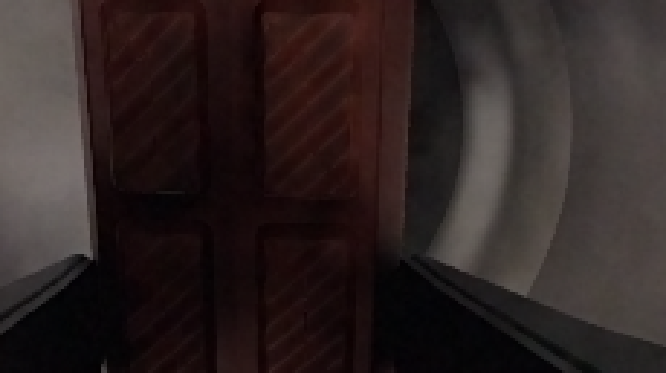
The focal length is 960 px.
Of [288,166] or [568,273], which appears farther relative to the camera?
[568,273]

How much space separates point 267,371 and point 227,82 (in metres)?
0.030

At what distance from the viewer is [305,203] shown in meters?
0.093

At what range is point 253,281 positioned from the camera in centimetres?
9.6

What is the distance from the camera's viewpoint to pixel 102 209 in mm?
94

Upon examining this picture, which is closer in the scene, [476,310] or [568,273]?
[476,310]

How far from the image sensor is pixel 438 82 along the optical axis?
13.3 cm

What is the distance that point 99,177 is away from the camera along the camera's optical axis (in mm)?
93

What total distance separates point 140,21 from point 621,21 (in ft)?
0.178

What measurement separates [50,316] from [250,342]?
27 millimetres

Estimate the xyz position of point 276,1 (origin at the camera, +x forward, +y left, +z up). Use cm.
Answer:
(8.5, 0.5, 1.7)

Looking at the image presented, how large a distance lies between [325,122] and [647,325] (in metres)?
0.050

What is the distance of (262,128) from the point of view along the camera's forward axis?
8.8cm

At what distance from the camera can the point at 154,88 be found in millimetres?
87

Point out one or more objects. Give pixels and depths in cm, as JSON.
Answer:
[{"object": "brown chocolate bar", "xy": [209, 328], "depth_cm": 9.7}]

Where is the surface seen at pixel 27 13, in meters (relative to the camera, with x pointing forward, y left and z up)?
(0.124, 0.040, 0.023)

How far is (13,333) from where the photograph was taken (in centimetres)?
6.5
